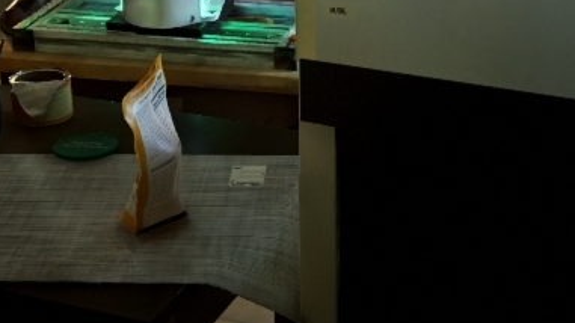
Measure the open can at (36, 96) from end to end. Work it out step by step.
Real size ≈ 8.3 cm
Endpoints: (12, 99), (72, 94)
Size in the image = √((72 - 12)² + (99 - 94)²) = 60 px
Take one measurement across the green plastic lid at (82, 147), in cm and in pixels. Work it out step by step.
Real size ≈ 9.0 cm
Endpoints: (52, 147), (118, 147)
Size in the image = 118 - 52 = 66 px
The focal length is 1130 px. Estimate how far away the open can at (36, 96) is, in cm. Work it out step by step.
Depth = focal length · real size / size in the image = 1130 · 8.3 / 60 = 156.3 cm
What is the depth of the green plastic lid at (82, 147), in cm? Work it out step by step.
Depth = focal length · real size / size in the image = 1130 · 9.0 / 66 = 154.1 cm
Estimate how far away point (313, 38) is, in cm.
116.2
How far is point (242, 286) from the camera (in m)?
1.27
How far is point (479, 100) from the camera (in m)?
1.12
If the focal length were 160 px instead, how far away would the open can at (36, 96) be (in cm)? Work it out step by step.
Depth = focal length · real size / size in the image = 160 · 8.3 / 60 = 22.1 cm
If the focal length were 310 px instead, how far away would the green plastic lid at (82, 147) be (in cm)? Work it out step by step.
Depth = focal length · real size / size in the image = 310 · 9.0 / 66 = 42.3 cm
